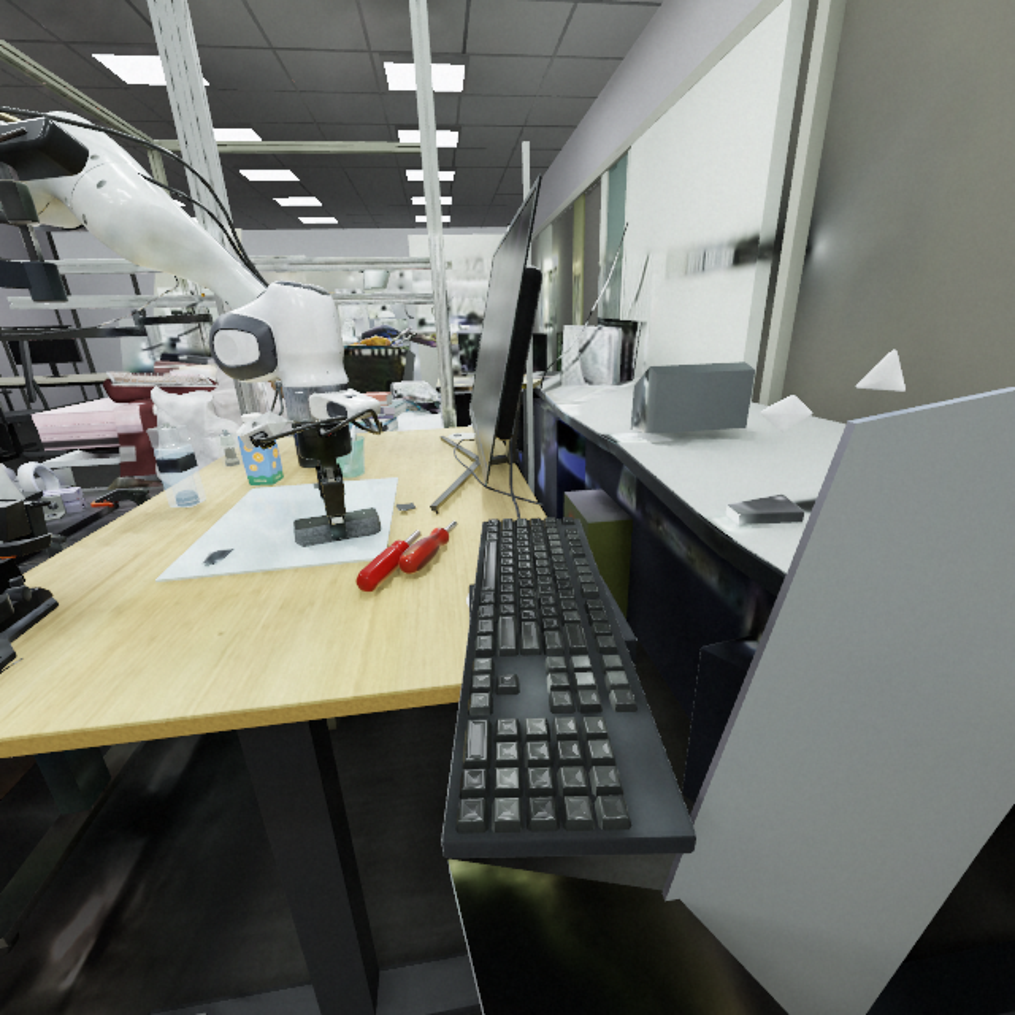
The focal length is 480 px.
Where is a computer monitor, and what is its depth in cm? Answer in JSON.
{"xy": [503, 424], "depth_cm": 84.7}
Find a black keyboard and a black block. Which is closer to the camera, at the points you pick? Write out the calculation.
Black keyboard: pixel (573, 785), depth ≈ 27.1 cm
Black block: pixel (357, 528), depth ≈ 74.4 cm
Comparison: 27.1 < 74.4
Closer to the camera: black keyboard
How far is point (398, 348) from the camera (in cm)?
223.4
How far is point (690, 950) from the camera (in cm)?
28.8
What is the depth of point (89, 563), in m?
0.702
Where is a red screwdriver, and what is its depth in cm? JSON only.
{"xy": [392, 554], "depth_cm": 63.6}
